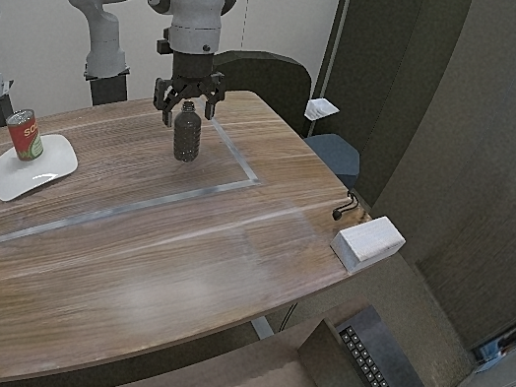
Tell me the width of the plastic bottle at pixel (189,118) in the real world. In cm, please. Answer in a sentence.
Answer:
To grasp the plastic bottle at pixel (189,118), the gripper must open about 5.7 cm.
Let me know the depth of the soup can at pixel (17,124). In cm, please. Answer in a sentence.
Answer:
The image puts the soup can at pixel (17,124) at a depth of 48.4 cm.
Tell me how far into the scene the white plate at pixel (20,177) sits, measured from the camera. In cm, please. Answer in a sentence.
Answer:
From the viewpoint of this photo, the white plate at pixel (20,177) is 53.1 cm away.
